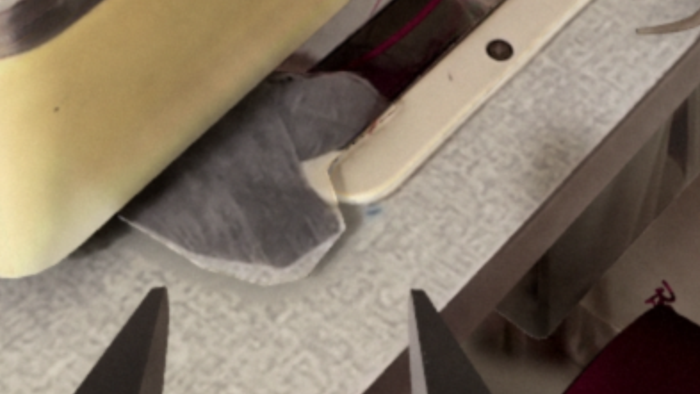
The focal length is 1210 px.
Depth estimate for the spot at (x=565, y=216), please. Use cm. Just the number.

29

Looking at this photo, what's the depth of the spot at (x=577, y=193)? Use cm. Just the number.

28

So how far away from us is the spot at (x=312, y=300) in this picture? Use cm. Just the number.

24

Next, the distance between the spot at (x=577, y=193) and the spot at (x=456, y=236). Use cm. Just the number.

4

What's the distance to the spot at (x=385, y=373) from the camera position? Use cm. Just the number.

24

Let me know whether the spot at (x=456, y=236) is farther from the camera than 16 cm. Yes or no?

yes

